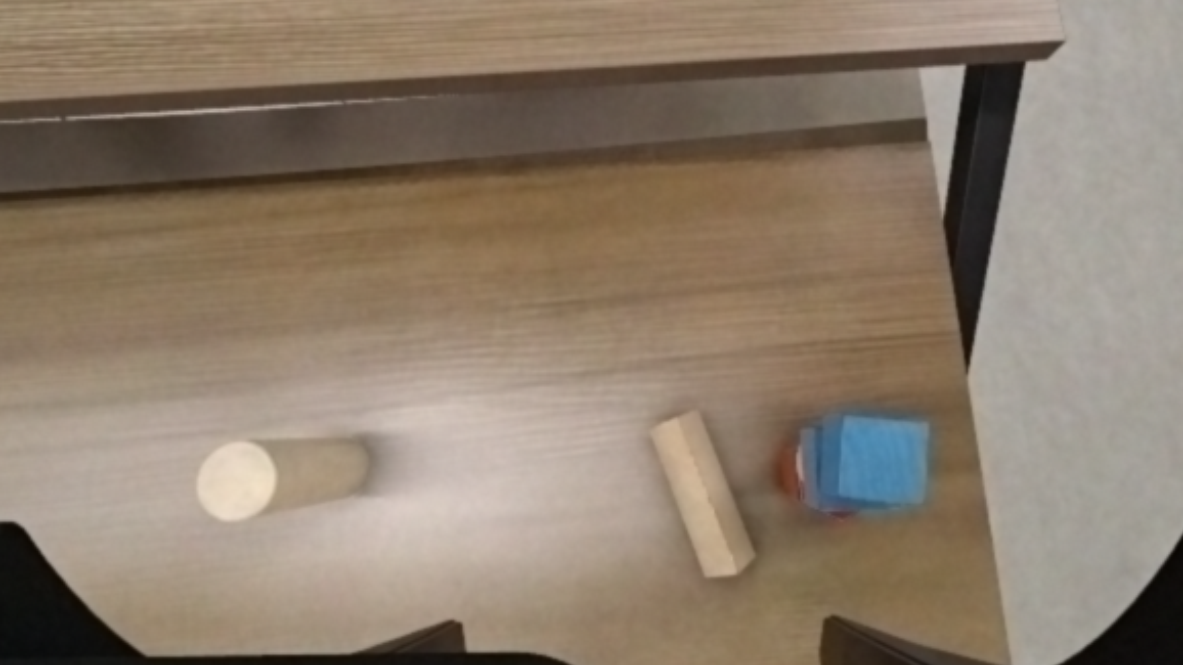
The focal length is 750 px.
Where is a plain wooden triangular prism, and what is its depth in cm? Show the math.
Position in the image: (678, 457)
Endpoints: (673, 417), (733, 574)
Size in pixels = √((733 - 673)² + (574 - 417)²) = 168 px
True size ≈ 7.6 cm
Distance from the camera = focal length · true size / size in pixels = 750 · 7.6 / 168 = 33.9 cm
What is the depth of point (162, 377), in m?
0.367
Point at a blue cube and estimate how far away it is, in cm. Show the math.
Position in the image: (881, 442)
Endpoints: (822, 454), (926, 463)
Size in pixels = √((926 - 822)² + (463 - 454)²) = 104 px
True size ≈ 3.6 cm
Distance from the camera = focal length · true size / size in pixels = 750 · 3.6 / 104 = 26.0 cm
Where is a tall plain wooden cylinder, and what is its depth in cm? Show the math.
Position in the image: (267, 469)
Endpoints: (281, 438), (284, 511)
Size in pixels = √((284 - 281)² + (511 - 438)²) = 73 px
True size ≈ 2.8 cm
Distance from the camera = focal length · true size / size in pixels = 750 · 2.8 / 73 = 28.8 cm
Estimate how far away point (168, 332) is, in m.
0.371
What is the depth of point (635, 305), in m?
0.386
